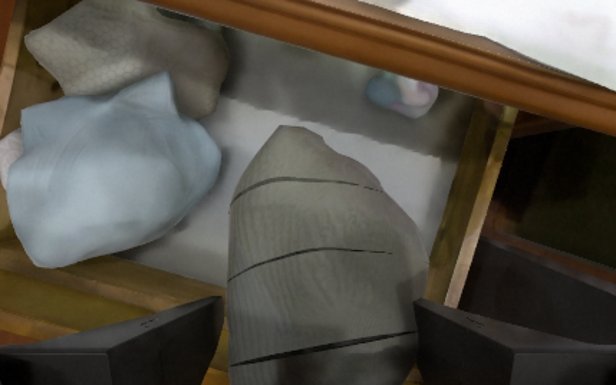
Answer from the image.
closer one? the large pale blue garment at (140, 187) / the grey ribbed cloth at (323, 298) The grey ribbed cloth
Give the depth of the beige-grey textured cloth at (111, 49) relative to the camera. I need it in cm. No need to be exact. 34 centimeters
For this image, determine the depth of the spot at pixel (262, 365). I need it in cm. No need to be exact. 13 centimeters
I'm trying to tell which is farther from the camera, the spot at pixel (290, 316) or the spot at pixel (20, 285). The spot at pixel (20, 285)
